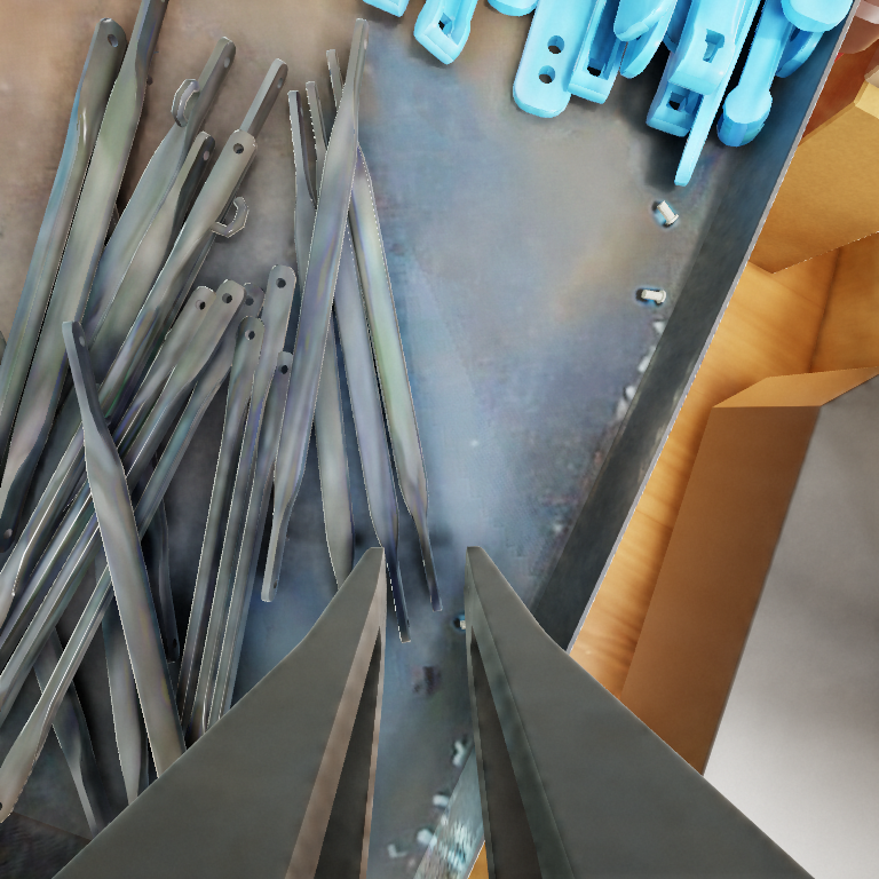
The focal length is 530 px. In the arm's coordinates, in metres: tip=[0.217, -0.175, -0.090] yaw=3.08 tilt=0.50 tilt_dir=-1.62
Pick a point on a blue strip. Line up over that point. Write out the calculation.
Blue strip: pixel (601, 57)
Where the gripper would land: (425, 562)
Offset right in the image ~ 0.037 m
Offset up in the image ~ 0.104 m
Image right, in the arm's axes = (cos(yaw), sin(yaw)) = (cos(3.08), sin(3.08)) = (-0.998, 0.062)
Image up, in the arm's axes = (-sin(yaw), cos(yaw)) = (-0.062, -0.998)
Move = offset right * image right + offset up * image up = 0.037 * (-0.998, 0.062) + 0.104 * (-0.062, -0.998) = (-0.043, -0.101) m
Goal = tip + move = (0.217, -0.175) + (-0.043, -0.101) = (0.174, -0.276) m
Distance to move = sqrt((-0.043)**2 + (-0.101)**2) = 0.110 m
Already lined up (within 0.02 m)? 0.110 >= 0.02, so no
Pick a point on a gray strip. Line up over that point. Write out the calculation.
Gray strip: pixel (116, 135)
Where the gripper would land: (425, 562)
Offset right in the image ~ -0.059 m
Offset up in the image ~ 0.087 m
Image right, in the arm's axes = (cos(yaw), sin(yaw)) = (cos(3.08), sin(3.08)) = (-0.998, 0.062)
Image up, in the arm's axes = (-sin(yaw), cos(yaw)) = (-0.062, -0.998)
Move = offset right * image right + offset up * image up = -0.059 * (-0.998, 0.062) + 0.087 * (-0.062, -0.998) = (0.053, -0.090) m
Goal = tip + move = (0.217, -0.175) + (0.053, -0.090) = (0.270, -0.265) m
Distance to move = sqrt(0.053**2 + (-0.090)**2) = 0.104 m
Already lined up (within 0.02 m)? 0.104 >= 0.02, so no
